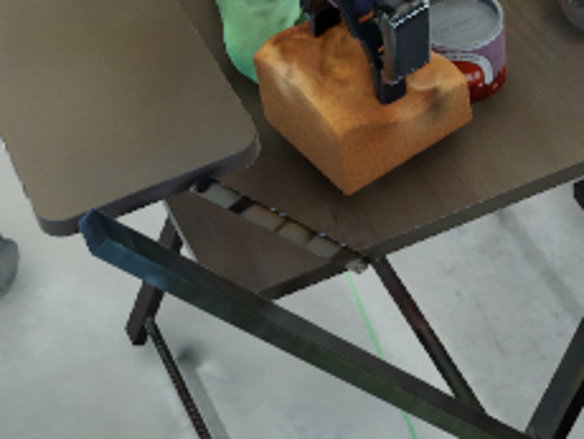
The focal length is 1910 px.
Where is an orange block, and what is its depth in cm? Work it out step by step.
Location: (318, 77)
Opposite edges: (325, 33), (405, 162)
Size in pixels = √((405 - 325)² + (162 - 33)²) = 152 px
Actual size ≈ 10.4 cm
Distance from the camera = focal length · actual size / size in pixels = 1910 · 10.4 / 152 = 130.7 cm
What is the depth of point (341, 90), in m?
1.282
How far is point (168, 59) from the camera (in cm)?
125.9
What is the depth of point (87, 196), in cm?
117.2
